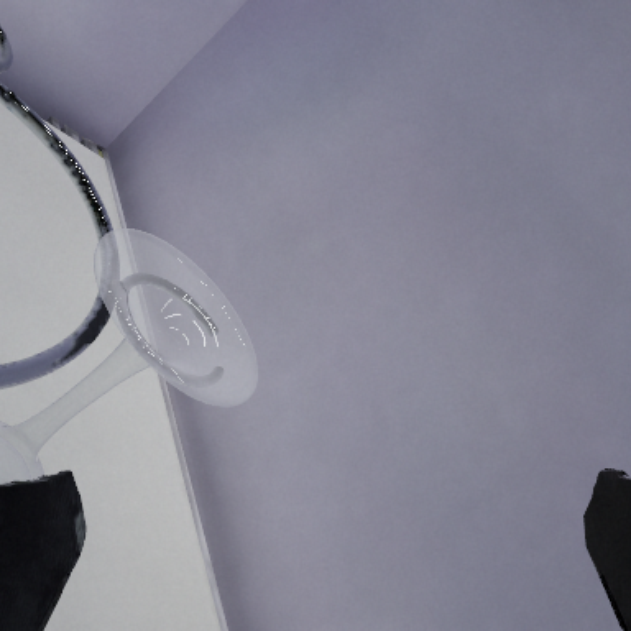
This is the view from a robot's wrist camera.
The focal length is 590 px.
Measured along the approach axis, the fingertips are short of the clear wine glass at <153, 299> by 99 millimetres.
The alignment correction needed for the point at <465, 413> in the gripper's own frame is 83 millimetres right and 197 millimetres down.
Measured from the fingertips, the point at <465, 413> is 340 millimetres away.
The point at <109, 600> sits 373 millimetres from the gripper's fingertips.
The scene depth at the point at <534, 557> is 364 millimetres.
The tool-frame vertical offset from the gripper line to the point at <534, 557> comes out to 240 millimetres down.
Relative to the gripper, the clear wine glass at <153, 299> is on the left.
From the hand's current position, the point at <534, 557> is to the right.
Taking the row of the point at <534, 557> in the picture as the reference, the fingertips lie above it.
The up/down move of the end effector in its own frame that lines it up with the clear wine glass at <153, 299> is 20 millimetres down.
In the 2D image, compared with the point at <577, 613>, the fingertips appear higher.
